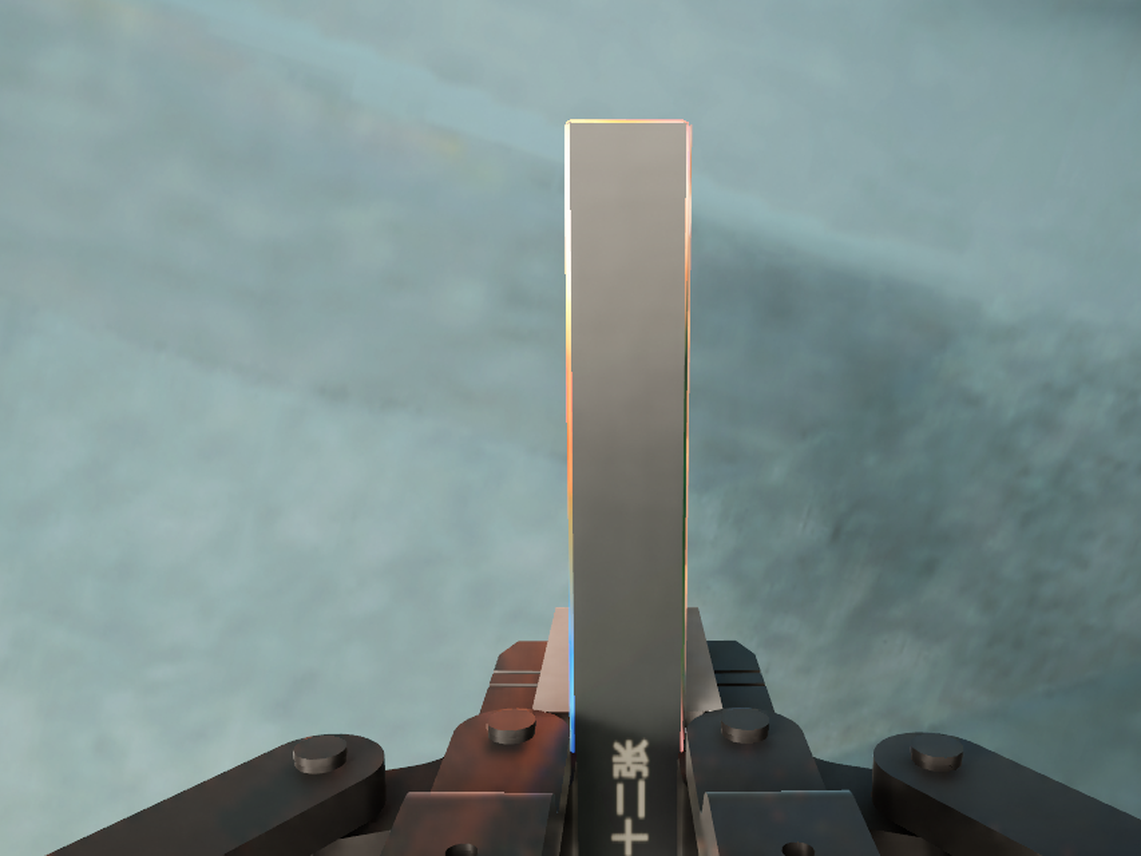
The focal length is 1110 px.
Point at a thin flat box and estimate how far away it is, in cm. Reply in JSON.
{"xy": [626, 562], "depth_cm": 11.6}
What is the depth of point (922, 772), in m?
0.10
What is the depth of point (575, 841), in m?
0.12
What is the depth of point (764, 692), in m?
0.14
